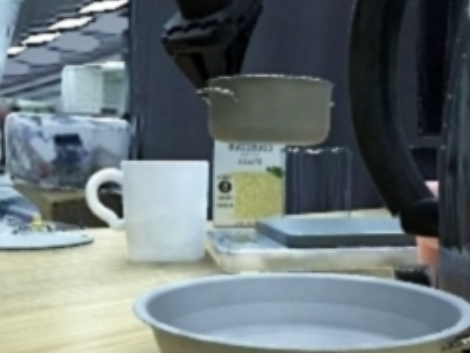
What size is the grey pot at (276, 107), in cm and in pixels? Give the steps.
Physical span ≈ 10.9 cm
Opposite edges: (209, 110), (329, 110)
Span in the image = 329 - 209 = 120 px
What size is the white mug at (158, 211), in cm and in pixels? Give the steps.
Physical span ≈ 9.1 cm
Opposite edges: (93, 211), (206, 211)
Span in the image = 206 - 93 = 113 px
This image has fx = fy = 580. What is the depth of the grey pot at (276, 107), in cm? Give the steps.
Depth = focal length * physical span / span in the image = 580 * 10.9 / 120 = 52.7 cm
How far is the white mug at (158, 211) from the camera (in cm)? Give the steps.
Depth = focal length * physical span / span in the image = 580 * 9.1 / 113 = 46.7 cm
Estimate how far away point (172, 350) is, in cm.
18.6
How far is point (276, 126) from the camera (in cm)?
50.0
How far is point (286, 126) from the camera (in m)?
0.501
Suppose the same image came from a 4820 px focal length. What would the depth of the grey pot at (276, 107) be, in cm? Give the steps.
Depth = focal length * physical span / span in the image = 4820 * 10.9 / 120 = 437.8 cm
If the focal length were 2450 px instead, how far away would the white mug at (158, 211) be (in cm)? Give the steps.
Depth = focal length * physical span / span in the image = 2450 * 9.1 / 113 = 197.3 cm
